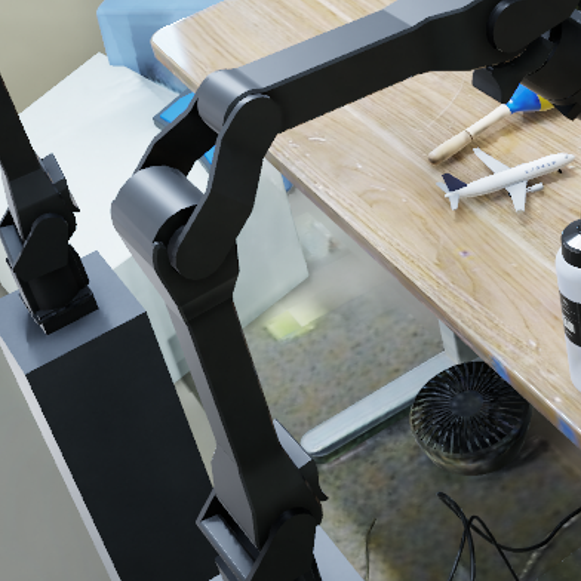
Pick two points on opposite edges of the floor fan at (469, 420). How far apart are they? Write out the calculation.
Physical size ≈ 20.4 cm
Endpoints: (428, 379), (511, 462)
Apparent size = √((511 − 428)² + (462 − 379)²) = 117 px
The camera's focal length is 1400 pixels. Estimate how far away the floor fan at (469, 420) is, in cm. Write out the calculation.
Distance from the camera = focal length × physical size ÷ apparent size = 1400 × 20.4 ÷ 117 = 244.1 cm
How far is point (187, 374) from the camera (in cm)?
269.4
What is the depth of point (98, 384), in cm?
146.8
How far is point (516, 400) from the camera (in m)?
2.370
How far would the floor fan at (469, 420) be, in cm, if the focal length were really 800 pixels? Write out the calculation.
Distance from the camera = focal length × physical size ÷ apparent size = 800 × 20.4 ÷ 117 = 139.5 cm
